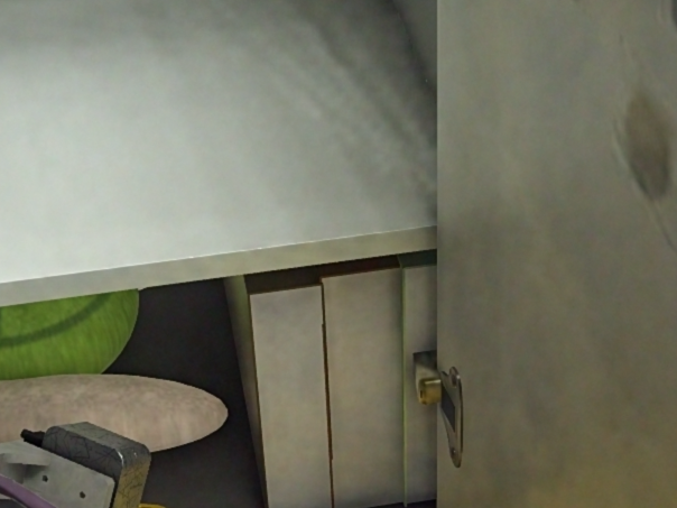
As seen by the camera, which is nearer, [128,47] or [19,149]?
[19,149]

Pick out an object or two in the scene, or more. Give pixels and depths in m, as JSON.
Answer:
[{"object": "book", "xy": [372, 313], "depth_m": 0.782}]

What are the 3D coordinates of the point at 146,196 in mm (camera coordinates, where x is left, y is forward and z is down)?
(93, 766, -28)

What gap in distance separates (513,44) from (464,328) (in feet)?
0.596

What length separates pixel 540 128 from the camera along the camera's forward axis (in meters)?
0.568

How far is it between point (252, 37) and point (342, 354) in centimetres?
20.2

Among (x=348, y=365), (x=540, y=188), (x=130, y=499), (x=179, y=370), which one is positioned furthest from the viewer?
(x=179, y=370)

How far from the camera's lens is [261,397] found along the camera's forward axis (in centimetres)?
80.3

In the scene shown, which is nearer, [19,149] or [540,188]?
[540,188]

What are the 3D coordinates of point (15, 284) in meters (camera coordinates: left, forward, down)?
(0.147, 0.718, 0.014)

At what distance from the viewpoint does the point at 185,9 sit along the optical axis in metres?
0.915

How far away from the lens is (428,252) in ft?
2.520

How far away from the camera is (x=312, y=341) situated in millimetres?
786

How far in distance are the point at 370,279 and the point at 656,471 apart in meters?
0.268

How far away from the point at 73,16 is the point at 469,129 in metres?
0.343

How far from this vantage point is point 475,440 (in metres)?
0.741

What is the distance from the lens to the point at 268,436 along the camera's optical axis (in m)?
0.820

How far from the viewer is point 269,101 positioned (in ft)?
2.727
